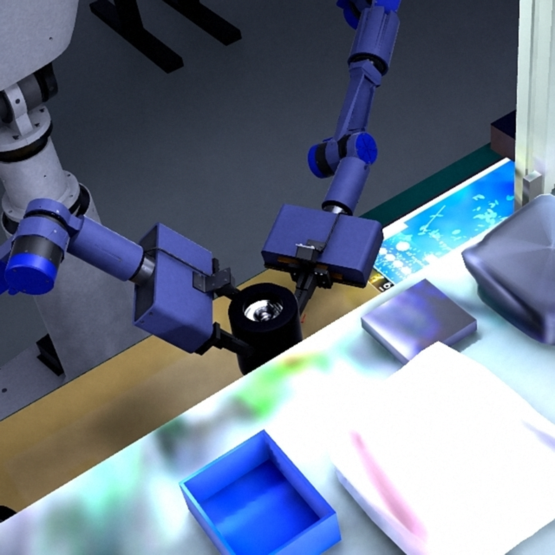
What's the camera's distance to the blue bin at (227,497) in inches? Roughly is fine. Roughly 33in
nearer the camera? the white bag at (455,436) or point (30,199) The white bag at (455,436)
How much distance separates the camera from the purple-grey box at (409,336) in inches? Roughly is fine. Roughly 36in
What is the depth value of point (11,146) in inches? Roughly is fine. Roughly 61in
Compare the depth of point (205,539) and point (368,116); which is closer to the camera? Point (205,539)
